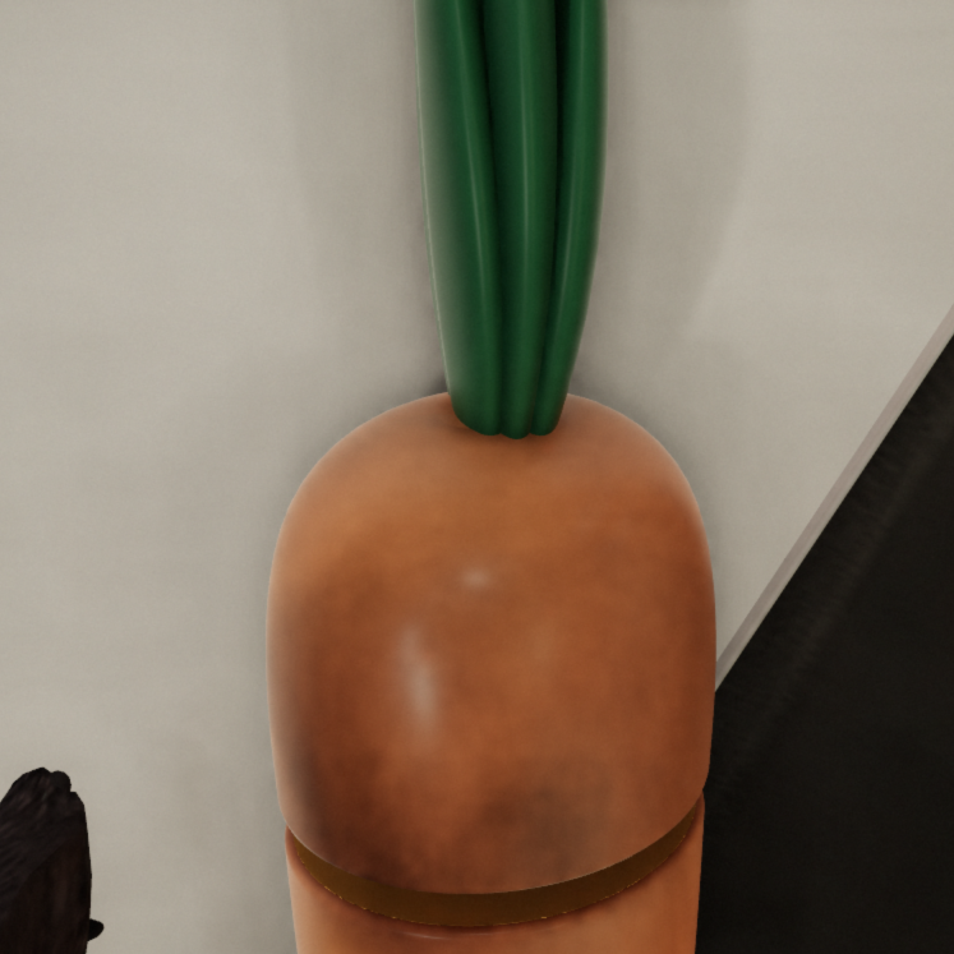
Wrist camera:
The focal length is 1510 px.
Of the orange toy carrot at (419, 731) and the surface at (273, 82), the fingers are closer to the orange toy carrot at (419, 731).
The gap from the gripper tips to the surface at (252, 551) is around 5.6 centimetres.
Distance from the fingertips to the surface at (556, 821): 1.4 centimetres.
